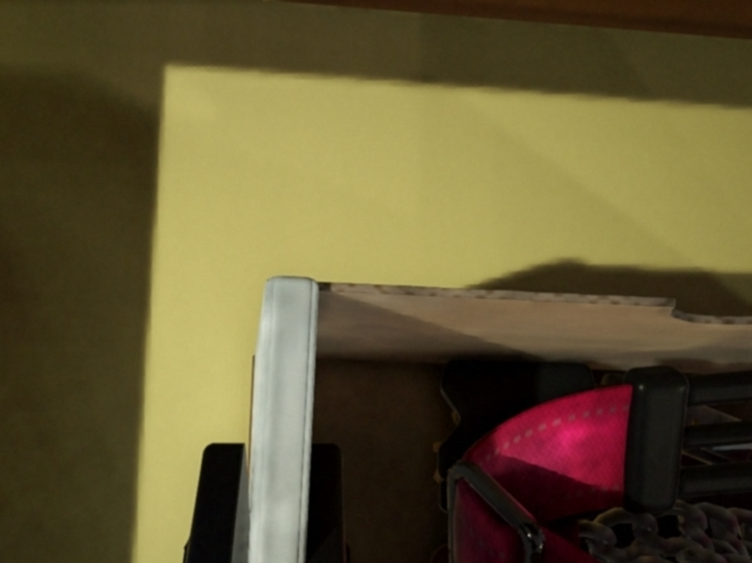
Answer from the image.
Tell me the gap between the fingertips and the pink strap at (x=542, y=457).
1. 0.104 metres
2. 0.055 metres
2. 0.055 metres
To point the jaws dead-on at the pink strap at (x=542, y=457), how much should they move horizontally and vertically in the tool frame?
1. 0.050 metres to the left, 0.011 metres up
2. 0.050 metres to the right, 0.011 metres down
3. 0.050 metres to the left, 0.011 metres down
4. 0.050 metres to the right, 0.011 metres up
2. 0.050 metres to the right, 0.011 metres down
